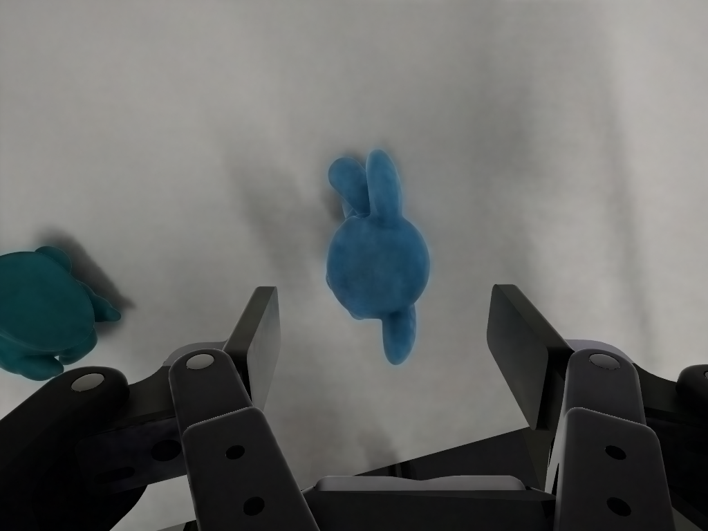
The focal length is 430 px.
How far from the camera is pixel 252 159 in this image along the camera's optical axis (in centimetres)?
21.1

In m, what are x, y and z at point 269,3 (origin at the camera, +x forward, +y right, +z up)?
(0.187, -0.037, 0.115)

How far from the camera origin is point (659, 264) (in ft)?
0.761

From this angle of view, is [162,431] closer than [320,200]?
Yes

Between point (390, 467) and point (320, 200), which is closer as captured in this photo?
point (320, 200)

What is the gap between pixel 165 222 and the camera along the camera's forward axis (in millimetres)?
223

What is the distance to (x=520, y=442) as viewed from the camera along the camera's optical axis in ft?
3.157

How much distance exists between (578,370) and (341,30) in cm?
17.3

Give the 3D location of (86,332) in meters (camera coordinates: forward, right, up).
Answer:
(0.208, -0.130, -0.033)

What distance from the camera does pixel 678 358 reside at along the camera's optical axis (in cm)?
25.4

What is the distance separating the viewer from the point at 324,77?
0.198 m

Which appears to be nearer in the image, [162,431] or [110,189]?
[162,431]

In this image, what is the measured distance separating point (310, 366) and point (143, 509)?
6.70 inches

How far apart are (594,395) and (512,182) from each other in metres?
0.161

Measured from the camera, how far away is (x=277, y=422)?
0.272 metres

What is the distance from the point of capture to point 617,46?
193mm

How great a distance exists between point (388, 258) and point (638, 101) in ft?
0.516
